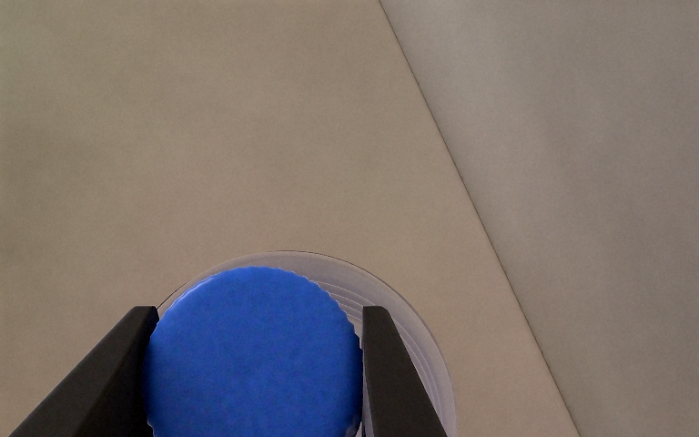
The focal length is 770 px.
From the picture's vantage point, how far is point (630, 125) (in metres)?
0.17

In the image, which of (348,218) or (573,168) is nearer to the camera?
(573,168)

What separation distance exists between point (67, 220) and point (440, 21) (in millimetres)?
171

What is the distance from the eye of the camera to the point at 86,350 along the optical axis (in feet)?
0.99

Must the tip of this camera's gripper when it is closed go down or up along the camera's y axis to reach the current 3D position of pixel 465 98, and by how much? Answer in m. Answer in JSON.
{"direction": "up", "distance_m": 0.061}

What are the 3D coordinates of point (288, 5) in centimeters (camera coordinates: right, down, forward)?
(-2.8, -9.7, 35.1)

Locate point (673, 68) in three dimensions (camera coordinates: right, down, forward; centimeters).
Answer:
(6.3, -2.9, 15.0)

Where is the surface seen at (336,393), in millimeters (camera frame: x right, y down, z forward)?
(-2, 22, 95)

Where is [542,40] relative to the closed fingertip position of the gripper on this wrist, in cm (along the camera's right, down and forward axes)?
(6.3, -6.3, 9.2)

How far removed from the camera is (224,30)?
13.65 inches

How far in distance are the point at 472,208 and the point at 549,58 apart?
0.12 m

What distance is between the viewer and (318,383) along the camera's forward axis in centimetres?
9.5

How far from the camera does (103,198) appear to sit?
32.1 cm

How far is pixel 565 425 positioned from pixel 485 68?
0.455ft

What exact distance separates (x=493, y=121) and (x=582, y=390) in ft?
0.33

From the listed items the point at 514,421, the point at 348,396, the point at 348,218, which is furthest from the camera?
the point at 348,218

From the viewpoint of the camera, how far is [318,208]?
31.9 cm

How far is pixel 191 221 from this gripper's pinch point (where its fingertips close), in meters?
0.21

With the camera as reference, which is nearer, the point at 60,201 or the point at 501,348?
the point at 501,348

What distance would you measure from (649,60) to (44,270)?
0.25 metres

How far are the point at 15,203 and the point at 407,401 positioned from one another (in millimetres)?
281

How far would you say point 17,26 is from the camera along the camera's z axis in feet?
1.14

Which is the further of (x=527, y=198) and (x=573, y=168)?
(x=527, y=198)

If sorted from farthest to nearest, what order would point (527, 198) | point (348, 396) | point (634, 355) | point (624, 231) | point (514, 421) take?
point (514, 421), point (527, 198), point (634, 355), point (624, 231), point (348, 396)

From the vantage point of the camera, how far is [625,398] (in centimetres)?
23.4

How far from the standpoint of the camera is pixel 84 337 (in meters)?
0.30

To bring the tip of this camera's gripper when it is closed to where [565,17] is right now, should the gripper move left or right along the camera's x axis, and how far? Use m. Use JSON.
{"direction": "right", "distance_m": 0.065}
